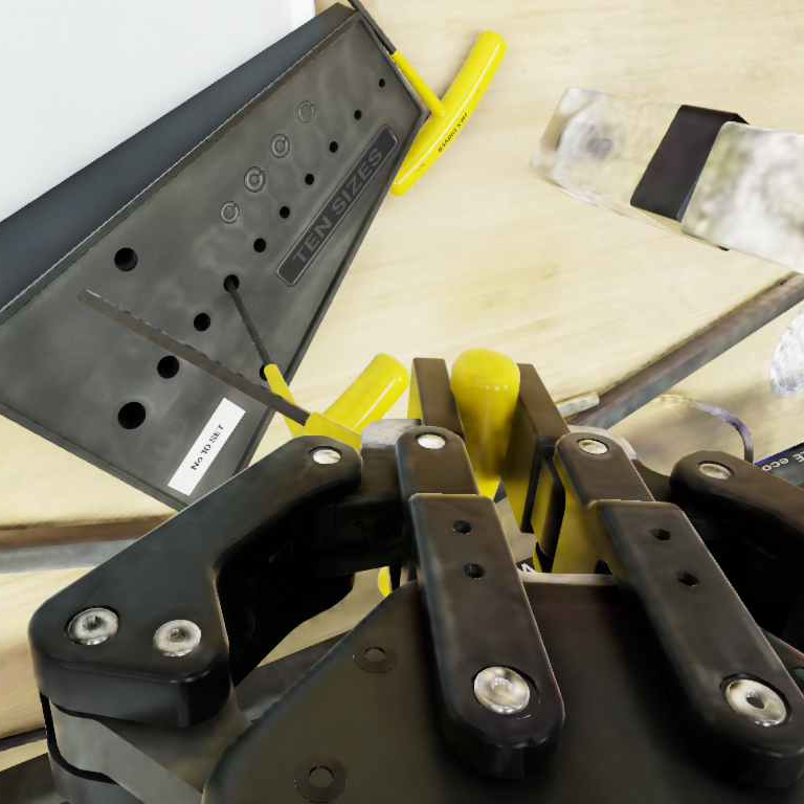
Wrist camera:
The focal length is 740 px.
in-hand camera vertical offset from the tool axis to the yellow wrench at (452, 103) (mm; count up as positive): +47
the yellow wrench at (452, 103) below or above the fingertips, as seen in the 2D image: above
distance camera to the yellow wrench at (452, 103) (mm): 324
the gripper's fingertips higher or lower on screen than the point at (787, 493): higher
